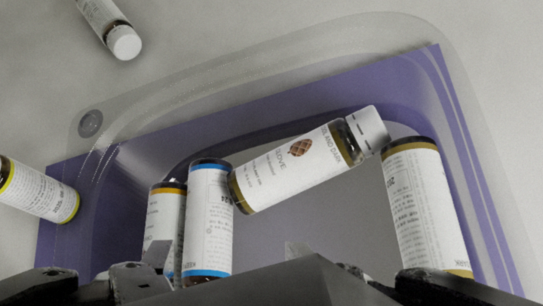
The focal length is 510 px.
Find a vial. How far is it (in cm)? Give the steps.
Location: (297, 157)
Edge pixels: (232, 199), (354, 138)
Apparent size = sqrt((354 - 232)^2 + (199 - 138)^2) = 136 px
True size ≈ 6.3 cm
Distance from the camera = focal length * true size / apparent size = 510 * 6.3 / 136 = 23.6 cm
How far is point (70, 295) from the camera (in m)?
0.126
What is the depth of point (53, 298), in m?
0.118
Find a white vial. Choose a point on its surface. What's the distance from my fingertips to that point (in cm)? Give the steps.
Where the fingertips would meet: pixel (229, 269), depth ≈ 17.7 cm
White vial: pixel (423, 237), depth ≈ 19.4 cm
Forward = object depth - fingertip depth = 19.4 - 17.7 = 1.7 cm
Right of the fingertips ≈ 7.4 cm
Down from the fingertips ≈ -0.7 cm
Total distance = sqrt(forward^2 + right^2 + down^2) = sqrt(1.7^2 + 7.4^2 + (-0.7)^2) = 7.6 cm
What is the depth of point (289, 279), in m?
0.044
